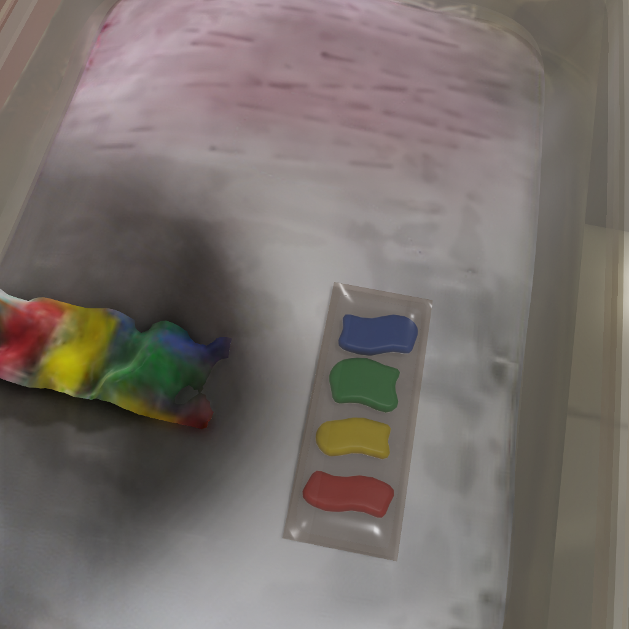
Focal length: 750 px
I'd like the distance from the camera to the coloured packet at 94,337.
Roughly 21.5 cm from the viewpoint.
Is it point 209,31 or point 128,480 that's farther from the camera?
Point 209,31, I'd say.
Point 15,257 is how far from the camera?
Roughly 23.4 cm.
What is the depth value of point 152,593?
Somewhere near 19.0 cm.
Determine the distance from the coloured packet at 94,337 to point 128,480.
roughly 4.2 cm
